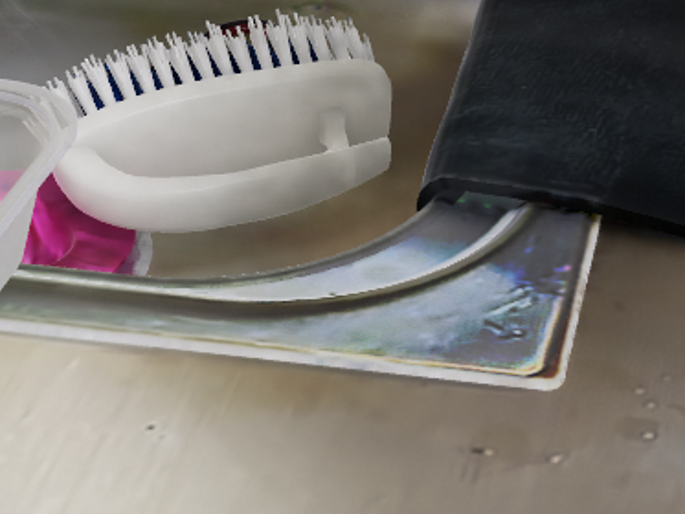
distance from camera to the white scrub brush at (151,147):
940 mm
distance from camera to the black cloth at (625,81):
705 mm
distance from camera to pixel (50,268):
638 mm
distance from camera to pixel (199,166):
953 mm
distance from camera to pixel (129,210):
908 mm
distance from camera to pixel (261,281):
631 mm
